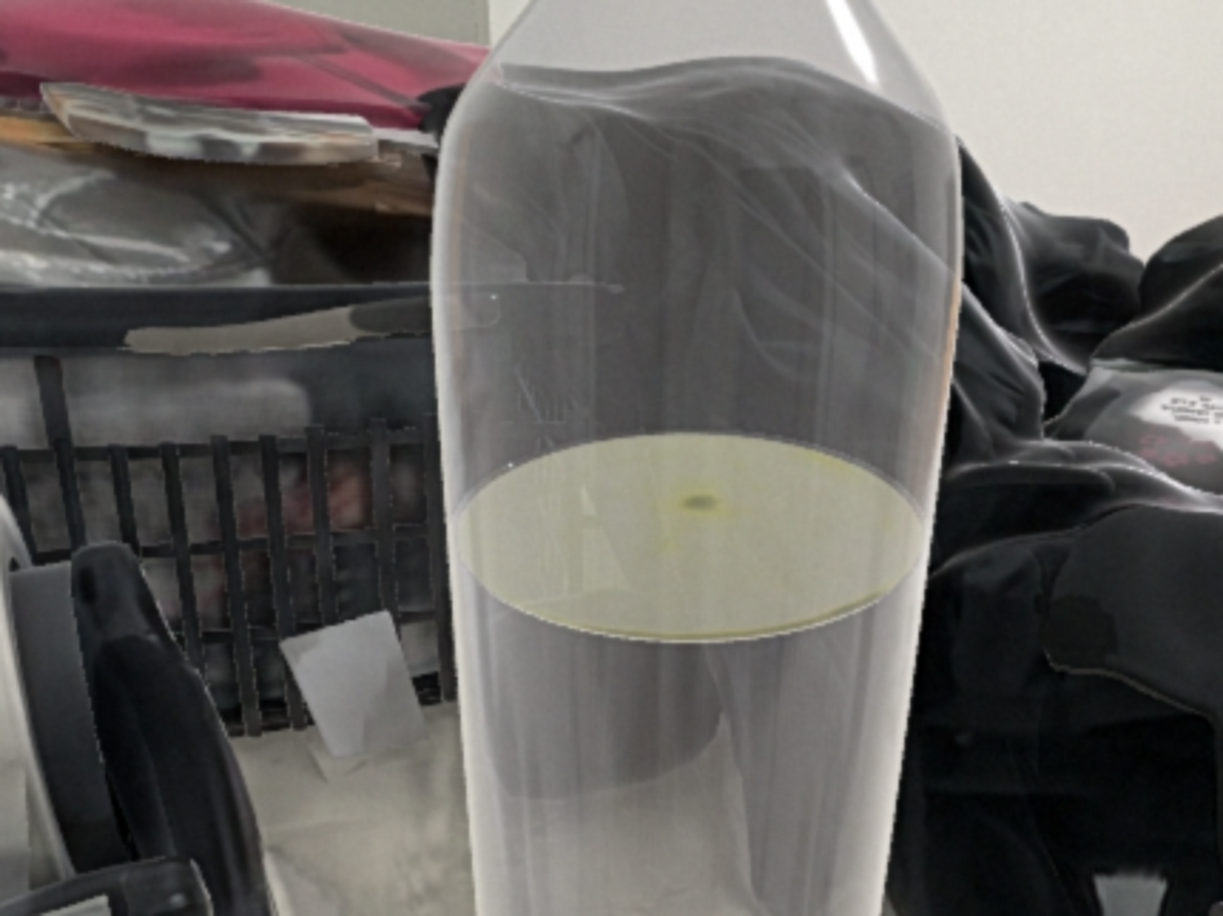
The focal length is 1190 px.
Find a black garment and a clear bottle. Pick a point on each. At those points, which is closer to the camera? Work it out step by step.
Black garment: pixel (1156, 618), depth: about 30.5 cm
Clear bottle: pixel (655, 408), depth: about 16.4 cm
Comparison: 16.4 < 30.5
Closer: clear bottle
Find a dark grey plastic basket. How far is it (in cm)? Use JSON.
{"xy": [368, 715], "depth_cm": 36.5}
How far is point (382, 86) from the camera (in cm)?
42.1
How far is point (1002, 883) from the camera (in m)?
0.315
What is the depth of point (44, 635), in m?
0.260
